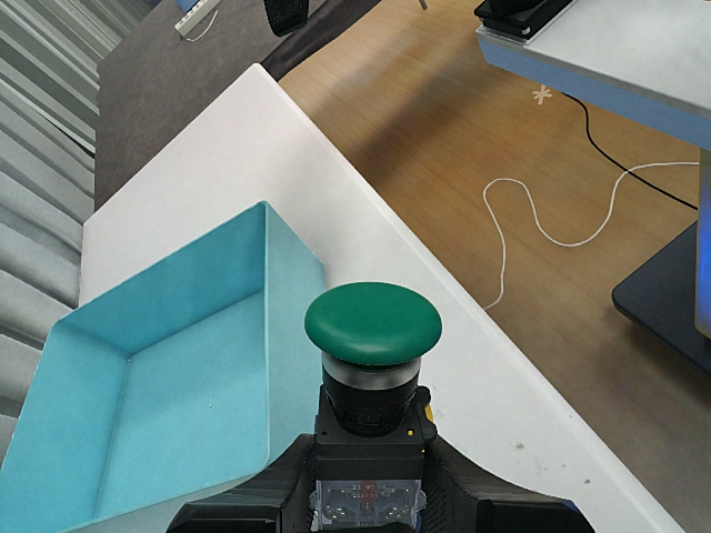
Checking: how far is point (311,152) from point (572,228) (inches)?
33

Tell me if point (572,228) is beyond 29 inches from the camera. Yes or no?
yes

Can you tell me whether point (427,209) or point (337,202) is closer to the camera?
point (337,202)

